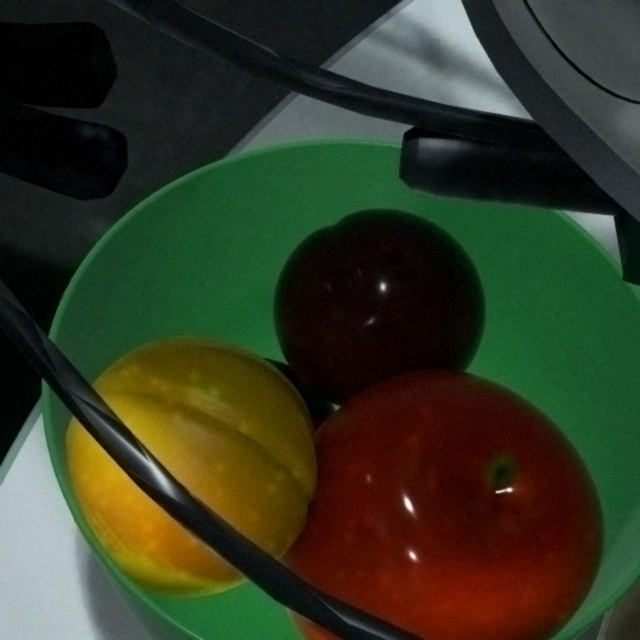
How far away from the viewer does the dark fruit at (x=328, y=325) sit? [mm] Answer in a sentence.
The camera sees the dark fruit at (x=328, y=325) at a depth of 605 millimetres.

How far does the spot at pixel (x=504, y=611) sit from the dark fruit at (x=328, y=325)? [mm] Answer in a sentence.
The distance separating the dark fruit at (x=328, y=325) and the spot at pixel (x=504, y=611) is roughly 86 millimetres.

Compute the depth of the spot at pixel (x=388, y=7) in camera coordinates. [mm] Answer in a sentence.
Along the camera's viewing axis, the spot at pixel (x=388, y=7) is 1733 millimetres out.

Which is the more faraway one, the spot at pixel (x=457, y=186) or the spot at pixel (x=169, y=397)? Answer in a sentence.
Of the two, the spot at pixel (x=457, y=186) and the spot at pixel (x=169, y=397), the farther is the spot at pixel (x=169, y=397).

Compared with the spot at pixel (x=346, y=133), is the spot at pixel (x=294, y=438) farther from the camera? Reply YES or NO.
NO.

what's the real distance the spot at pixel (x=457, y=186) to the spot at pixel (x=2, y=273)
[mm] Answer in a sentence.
The direct distance between the spot at pixel (x=457, y=186) and the spot at pixel (x=2, y=273) works out to 1232 millimetres.

